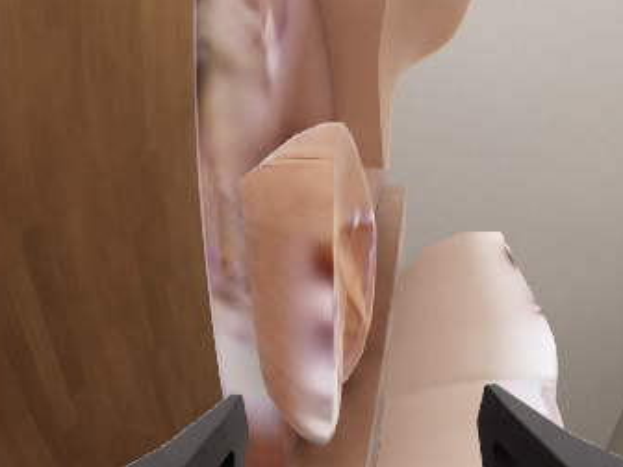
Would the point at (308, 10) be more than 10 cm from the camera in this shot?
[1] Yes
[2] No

1

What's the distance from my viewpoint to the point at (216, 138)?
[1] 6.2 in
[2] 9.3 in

1

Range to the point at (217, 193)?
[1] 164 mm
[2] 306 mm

1

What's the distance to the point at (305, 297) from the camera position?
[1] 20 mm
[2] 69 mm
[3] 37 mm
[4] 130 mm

4

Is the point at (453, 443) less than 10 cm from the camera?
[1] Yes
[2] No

2

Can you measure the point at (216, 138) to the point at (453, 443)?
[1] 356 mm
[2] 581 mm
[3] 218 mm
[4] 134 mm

3

